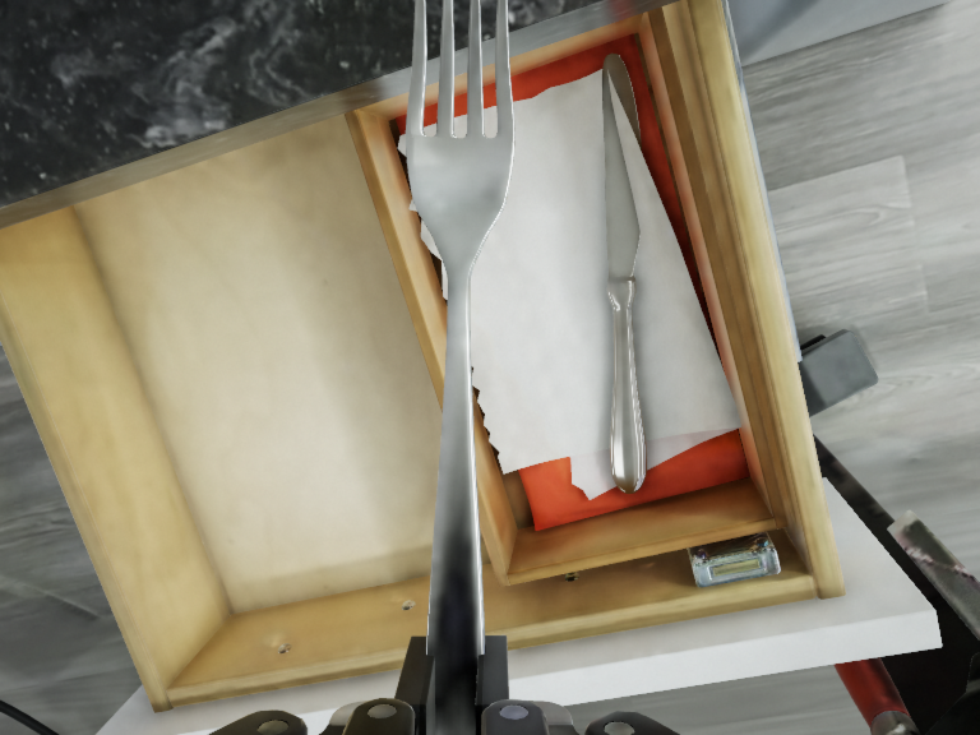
vertical distance from gripper axis to the butter knife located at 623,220 (end-effector frame)?
Up by 14.8 centimetres
side-to-side offset of the butter knife from fingertips
Right by 7.7 centimetres
So is the red napkin located at 544,499 left of the fingers, or right of them?
Right
